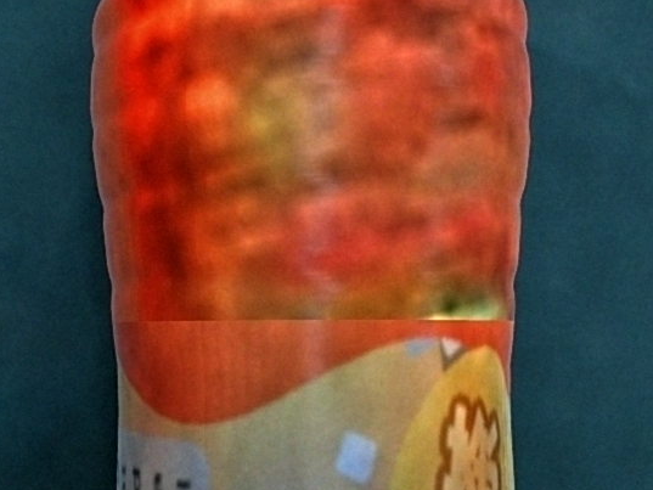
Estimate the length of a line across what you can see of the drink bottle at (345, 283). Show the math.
Actual size ≈ 5.3 cm
Edge pixels: (111, 283), (512, 283)
Apparent size = 512 − 111 = 401 px
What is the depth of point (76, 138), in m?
0.16
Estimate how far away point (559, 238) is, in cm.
18.2
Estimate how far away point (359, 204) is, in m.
0.10
